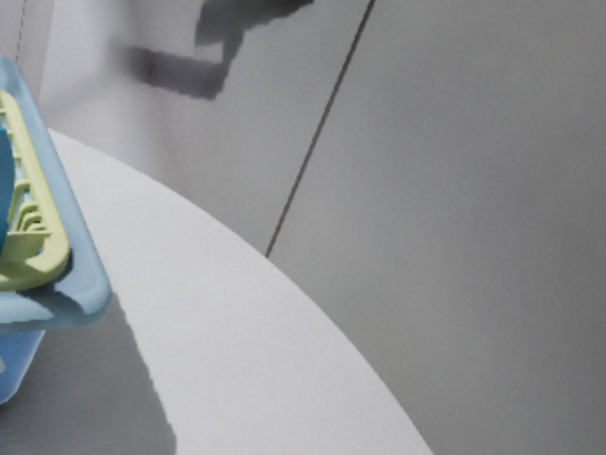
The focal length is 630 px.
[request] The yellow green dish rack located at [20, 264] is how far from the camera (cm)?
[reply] 26.5 cm
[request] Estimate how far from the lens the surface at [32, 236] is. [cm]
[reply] 28.4 cm
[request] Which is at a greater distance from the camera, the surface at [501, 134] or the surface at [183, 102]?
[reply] the surface at [183, 102]
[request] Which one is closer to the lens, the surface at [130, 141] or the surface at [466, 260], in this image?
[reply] the surface at [466, 260]
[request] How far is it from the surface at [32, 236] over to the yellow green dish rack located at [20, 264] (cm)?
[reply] 2.2 cm
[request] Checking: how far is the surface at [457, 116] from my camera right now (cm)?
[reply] 74.6 cm
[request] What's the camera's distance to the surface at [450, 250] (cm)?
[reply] 77.1 cm
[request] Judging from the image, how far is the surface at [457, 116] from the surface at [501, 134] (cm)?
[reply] 6.1 cm
